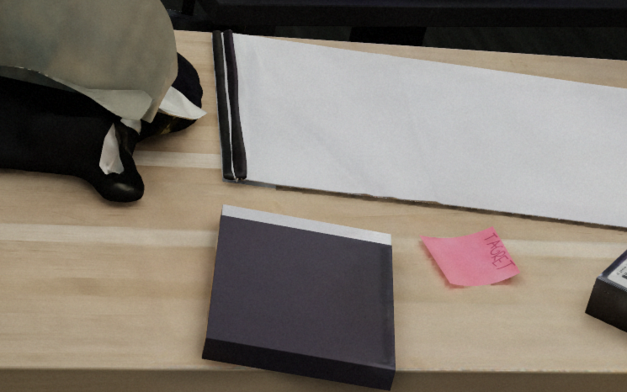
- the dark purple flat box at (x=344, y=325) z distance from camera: 1.54 m
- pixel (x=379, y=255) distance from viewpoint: 1.65 m
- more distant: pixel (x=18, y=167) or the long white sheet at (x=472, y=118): the long white sheet at (x=472, y=118)
